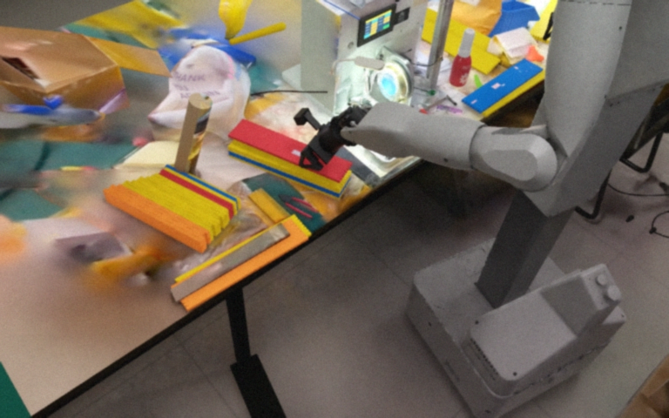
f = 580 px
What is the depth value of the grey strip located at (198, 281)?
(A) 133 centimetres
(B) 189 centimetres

A

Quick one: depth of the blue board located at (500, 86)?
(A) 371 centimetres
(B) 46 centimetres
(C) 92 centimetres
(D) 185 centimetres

D

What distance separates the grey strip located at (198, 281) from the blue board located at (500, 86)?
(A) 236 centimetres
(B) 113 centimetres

B

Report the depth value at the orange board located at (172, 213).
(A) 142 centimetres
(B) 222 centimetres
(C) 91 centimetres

A

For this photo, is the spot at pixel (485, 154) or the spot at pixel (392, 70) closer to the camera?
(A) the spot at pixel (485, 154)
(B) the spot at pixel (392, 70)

A

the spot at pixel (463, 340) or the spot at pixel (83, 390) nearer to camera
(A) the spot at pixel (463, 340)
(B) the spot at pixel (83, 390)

B

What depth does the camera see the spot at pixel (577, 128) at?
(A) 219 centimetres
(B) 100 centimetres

B

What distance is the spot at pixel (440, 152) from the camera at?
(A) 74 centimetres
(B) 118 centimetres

B

